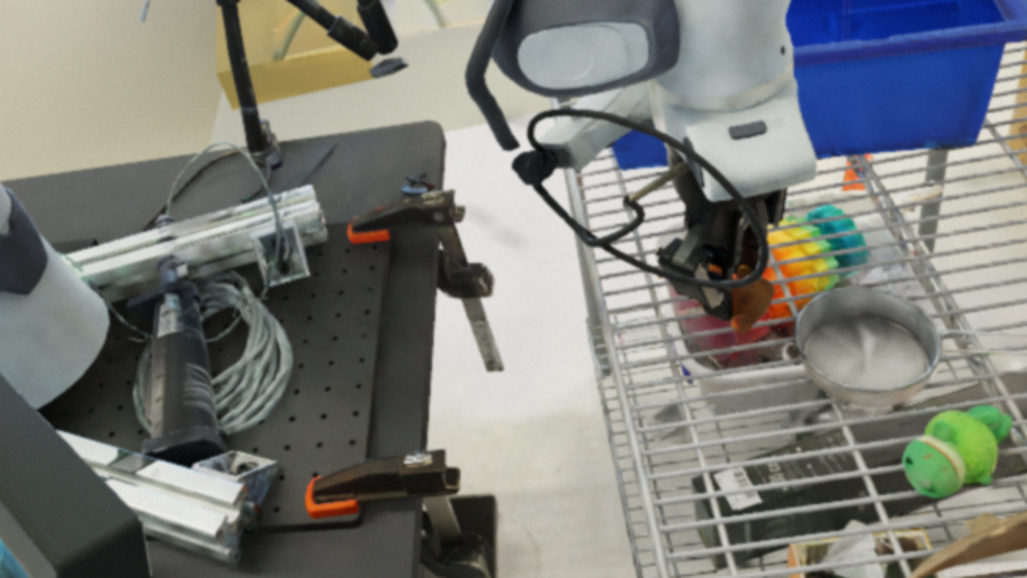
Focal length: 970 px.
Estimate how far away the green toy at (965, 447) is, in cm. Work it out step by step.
Real span: about 7.4 cm
Edges: (903, 467), (1007, 435)
Span in the image = sqrt((1007 - 903)^2 + (467 - 435)^2) = 109 px
Distance from the camera = focal length * real span / span in the image = 970 * 7.4 / 109 = 65.9 cm
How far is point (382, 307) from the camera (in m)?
0.824
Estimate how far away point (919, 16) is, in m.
0.899
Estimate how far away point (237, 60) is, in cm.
98.2
